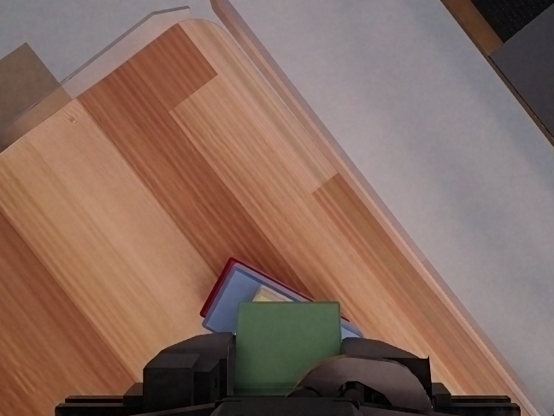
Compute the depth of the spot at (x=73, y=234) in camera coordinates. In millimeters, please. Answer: 327 millimetres
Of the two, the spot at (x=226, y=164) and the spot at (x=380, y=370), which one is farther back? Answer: The spot at (x=226, y=164)
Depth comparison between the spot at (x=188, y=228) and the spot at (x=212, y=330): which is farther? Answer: The spot at (x=188, y=228)
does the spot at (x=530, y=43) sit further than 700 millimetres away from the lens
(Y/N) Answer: N
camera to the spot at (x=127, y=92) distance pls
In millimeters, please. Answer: 329 millimetres
